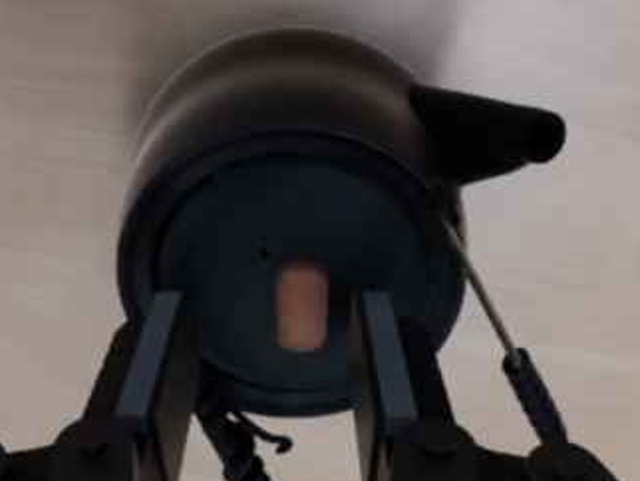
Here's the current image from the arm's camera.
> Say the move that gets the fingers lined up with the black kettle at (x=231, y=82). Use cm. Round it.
Move the gripper 1 cm left and 4 cm up.
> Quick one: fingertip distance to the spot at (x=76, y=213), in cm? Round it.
It's 11 cm.
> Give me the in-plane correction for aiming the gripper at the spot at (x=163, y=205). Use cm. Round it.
The offset is 2 cm left and 2 cm up.
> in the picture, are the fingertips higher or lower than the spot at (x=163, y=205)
In the picture, the fingertips appear lower than the spot at (x=163, y=205).
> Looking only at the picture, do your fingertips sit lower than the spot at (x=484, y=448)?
No.
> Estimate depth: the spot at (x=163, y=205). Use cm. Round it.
Approximately 13 cm.
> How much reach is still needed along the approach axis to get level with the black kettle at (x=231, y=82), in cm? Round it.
The black kettle at (x=231, y=82): 4 cm.
